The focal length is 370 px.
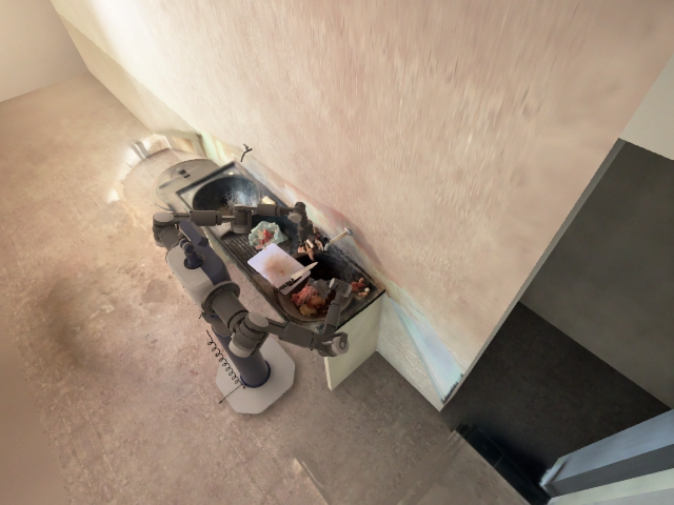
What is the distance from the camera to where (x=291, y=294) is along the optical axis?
7.241 ft

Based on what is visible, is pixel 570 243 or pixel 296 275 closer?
pixel 296 275

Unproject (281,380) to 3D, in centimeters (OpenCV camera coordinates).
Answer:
(-38.0, 87.9, 256.4)

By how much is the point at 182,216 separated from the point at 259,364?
107.7 centimetres

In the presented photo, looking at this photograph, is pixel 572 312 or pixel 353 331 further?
pixel 572 312

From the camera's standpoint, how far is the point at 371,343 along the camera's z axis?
253.3cm

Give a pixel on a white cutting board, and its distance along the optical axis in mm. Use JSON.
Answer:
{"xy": [277, 262], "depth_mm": 2191}

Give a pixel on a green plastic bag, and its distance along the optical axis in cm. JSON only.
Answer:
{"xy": [256, 243], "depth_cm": 236.0}

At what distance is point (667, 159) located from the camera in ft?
5.578

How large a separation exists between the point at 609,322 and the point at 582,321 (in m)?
0.172

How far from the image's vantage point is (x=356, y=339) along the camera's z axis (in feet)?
7.430

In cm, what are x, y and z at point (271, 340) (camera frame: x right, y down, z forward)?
(-48.6, 64.9, 275.2)

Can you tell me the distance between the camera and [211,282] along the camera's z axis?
1531 millimetres

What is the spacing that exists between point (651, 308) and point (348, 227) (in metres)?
1.816

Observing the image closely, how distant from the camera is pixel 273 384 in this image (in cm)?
254.8

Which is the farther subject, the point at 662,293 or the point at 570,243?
the point at 570,243

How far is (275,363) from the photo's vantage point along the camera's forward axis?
8.663 ft

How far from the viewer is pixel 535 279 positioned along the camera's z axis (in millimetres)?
2685

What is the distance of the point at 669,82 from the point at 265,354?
2519 mm
